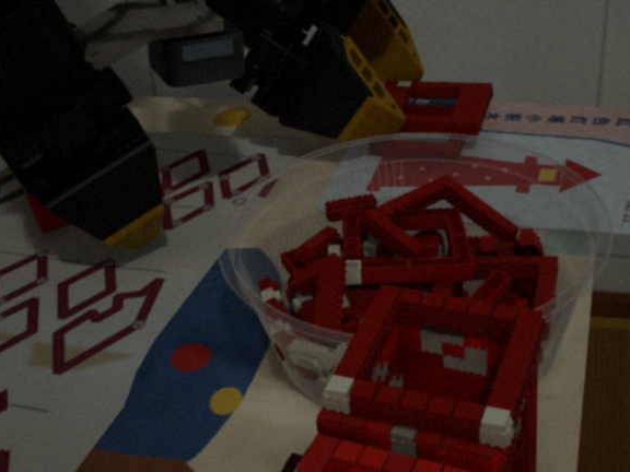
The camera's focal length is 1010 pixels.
If I'm looking through this camera, how far away is the red bar @ (304, 255)?

~47.0cm

What distance separates pixel (91, 158) from the camera?

~49.2cm

Estimate the camera's range to pixel (610, 197).

~55.1cm

